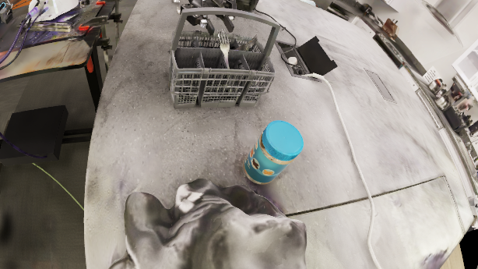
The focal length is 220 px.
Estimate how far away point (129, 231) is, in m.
0.304
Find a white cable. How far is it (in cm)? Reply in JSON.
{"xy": [359, 171], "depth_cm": 57.3}
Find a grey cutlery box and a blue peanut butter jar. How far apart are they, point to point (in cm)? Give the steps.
Grey cutlery box: at (202, 66), depth ≈ 40.2 cm
Blue peanut butter jar: at (261, 172), depth ≈ 40.5 cm
Offset across the image ≈ 24.4 cm
Depth offset = 40.5 - 40.2 = 0.3 cm
Straight-line distance = sqrt(offset across the image^2 + depth offset^2) = sqrt(24.4^2 + 0.3^2) = 24.4 cm
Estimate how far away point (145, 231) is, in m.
0.312
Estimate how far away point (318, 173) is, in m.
0.525
